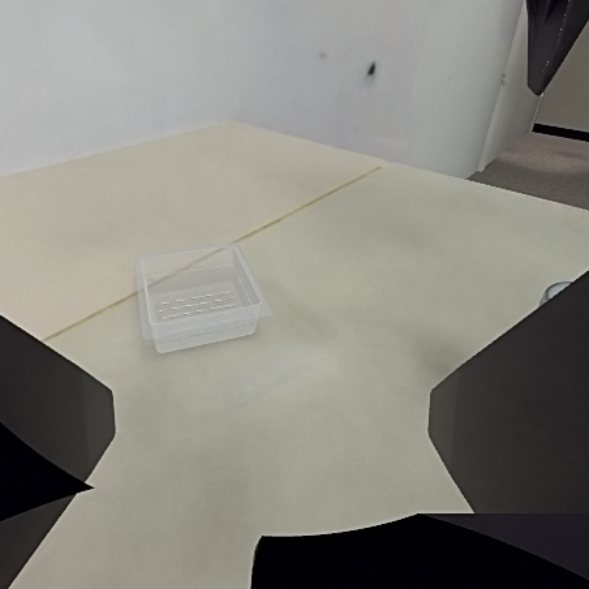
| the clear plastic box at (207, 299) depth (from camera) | 40.6 cm |
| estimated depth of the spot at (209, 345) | 35.8 cm |
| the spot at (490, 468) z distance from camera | 7.7 cm |
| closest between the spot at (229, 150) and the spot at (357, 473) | the spot at (357, 473) |
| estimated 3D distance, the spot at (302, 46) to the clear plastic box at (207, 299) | 94.2 cm |
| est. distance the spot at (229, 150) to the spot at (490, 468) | 77.7 cm |
